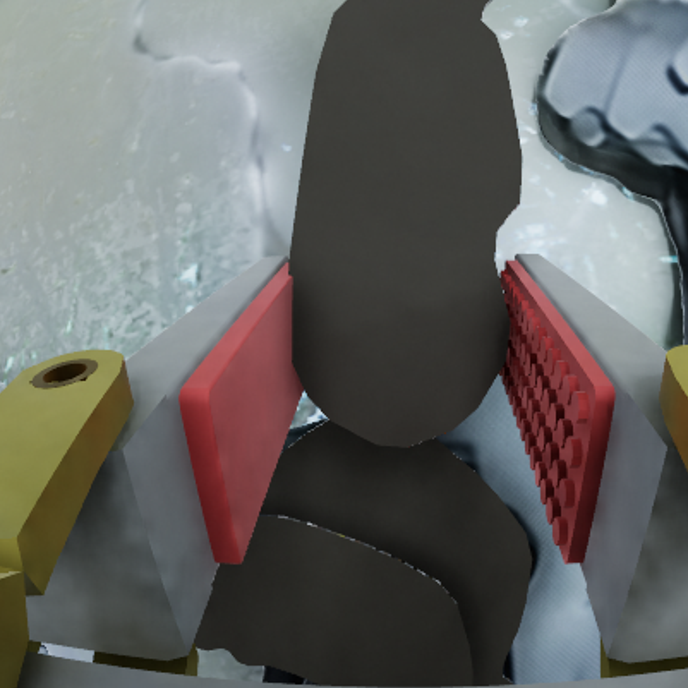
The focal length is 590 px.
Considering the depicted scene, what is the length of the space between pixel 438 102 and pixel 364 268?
33 millimetres

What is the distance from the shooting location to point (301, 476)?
138mm

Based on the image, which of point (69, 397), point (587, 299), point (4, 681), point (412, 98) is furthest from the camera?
point (412, 98)

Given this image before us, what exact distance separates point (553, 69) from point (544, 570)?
14.3cm

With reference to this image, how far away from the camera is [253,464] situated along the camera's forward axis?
0.069m

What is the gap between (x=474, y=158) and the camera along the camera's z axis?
93 millimetres

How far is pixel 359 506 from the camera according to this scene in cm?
13.5

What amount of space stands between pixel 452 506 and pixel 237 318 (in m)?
0.082

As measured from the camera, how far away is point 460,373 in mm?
90

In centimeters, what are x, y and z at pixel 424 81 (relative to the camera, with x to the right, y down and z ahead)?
(1.3, -4.7, 9.7)

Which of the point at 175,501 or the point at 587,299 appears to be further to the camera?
the point at 587,299

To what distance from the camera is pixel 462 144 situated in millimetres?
94

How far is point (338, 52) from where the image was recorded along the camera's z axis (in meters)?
0.100

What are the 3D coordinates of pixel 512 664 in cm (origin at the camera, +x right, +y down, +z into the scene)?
(4.5, 8.6, 13.8)

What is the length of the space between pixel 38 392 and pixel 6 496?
0.015 meters

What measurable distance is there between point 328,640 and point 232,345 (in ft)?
0.311

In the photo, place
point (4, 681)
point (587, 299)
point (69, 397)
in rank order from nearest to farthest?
point (4, 681), point (69, 397), point (587, 299)

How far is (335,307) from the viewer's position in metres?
0.094

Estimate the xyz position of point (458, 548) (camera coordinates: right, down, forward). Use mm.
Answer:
(27, 48, 132)

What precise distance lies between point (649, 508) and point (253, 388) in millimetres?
46

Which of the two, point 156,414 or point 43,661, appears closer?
point 43,661

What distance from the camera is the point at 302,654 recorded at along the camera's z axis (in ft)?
0.423
